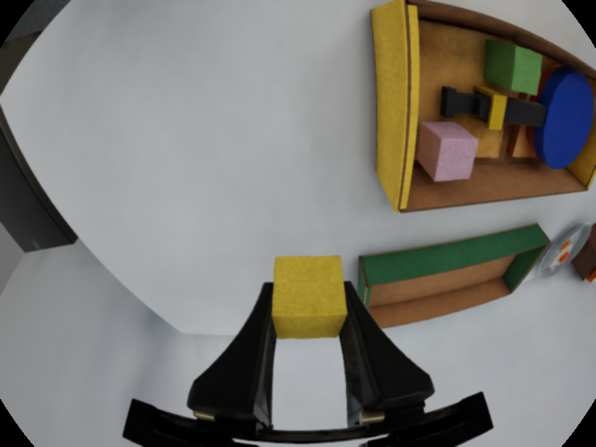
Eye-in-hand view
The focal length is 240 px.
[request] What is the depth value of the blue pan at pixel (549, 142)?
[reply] about 12.3 cm
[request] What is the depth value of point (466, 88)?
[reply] about 13.1 cm
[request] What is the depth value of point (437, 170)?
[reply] about 14.6 cm
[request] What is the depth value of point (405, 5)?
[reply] about 7.1 cm
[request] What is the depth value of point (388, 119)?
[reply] about 14.1 cm
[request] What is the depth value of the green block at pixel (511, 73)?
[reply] about 9.0 cm
